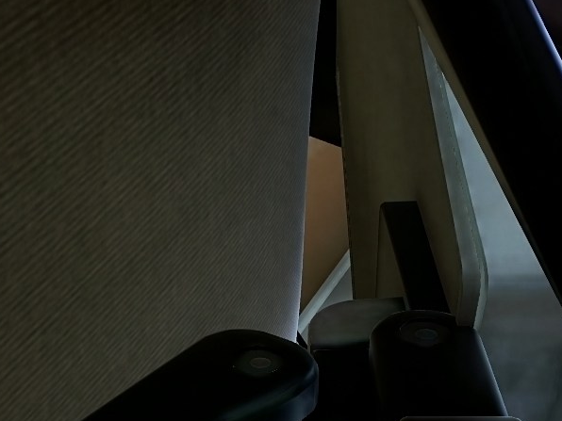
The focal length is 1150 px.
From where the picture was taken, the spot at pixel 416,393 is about 4.4 inches away.
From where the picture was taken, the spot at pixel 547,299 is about 4.8 inches away.
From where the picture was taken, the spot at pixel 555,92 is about 1.8 inches away.
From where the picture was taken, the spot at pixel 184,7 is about 13.3 inches away.
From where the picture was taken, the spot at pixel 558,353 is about 5.0 inches away.
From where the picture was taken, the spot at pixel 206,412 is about 4.3 inches away.
